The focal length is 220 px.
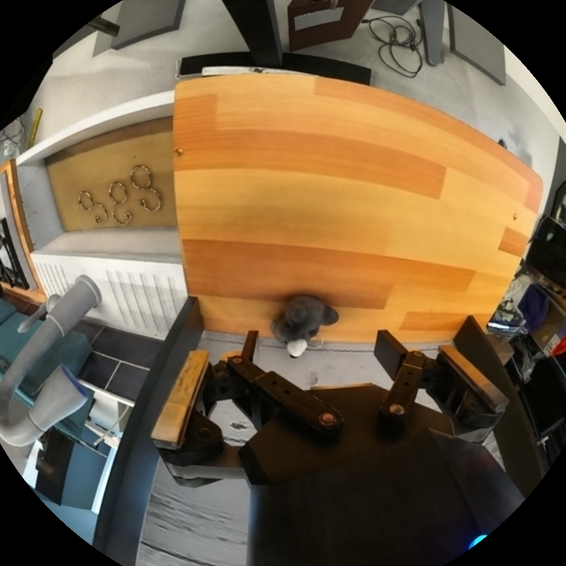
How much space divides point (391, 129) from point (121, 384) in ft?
1.178

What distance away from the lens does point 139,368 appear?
217mm

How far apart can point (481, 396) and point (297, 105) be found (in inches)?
7.87

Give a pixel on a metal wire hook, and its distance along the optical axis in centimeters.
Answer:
(148,173), 22.8 centimeters

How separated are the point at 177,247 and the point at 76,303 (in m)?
0.150

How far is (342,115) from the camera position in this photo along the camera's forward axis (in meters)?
0.124

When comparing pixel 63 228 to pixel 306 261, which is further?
pixel 63 228

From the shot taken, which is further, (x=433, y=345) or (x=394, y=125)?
(x=433, y=345)

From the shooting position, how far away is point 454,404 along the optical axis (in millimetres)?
83

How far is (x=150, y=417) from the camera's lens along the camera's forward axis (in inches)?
4.71

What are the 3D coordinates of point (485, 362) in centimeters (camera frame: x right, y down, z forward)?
(23.6, 9.3, 17.4)

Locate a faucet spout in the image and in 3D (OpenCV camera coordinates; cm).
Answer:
[58, 397], at (-16.5, 8.4, 8.9)

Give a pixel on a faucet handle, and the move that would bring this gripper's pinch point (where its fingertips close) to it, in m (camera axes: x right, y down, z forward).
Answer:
(43, 308), offset (-0.346, -0.007, 0.008)

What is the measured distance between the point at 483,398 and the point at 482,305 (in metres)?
0.229

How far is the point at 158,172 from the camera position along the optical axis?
0.761 feet

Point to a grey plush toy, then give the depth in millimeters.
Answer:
(296, 329), 191 millimeters

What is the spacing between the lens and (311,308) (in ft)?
0.626

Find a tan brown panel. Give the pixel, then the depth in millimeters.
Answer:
(84, 158), 200 millimeters

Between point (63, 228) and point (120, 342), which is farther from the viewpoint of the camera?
point (63, 228)

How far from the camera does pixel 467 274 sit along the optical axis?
7.38 inches

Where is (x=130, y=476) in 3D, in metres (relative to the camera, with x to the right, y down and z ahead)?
(-0.096, 0.122, 0.079)

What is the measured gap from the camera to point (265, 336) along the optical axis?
0.801 ft
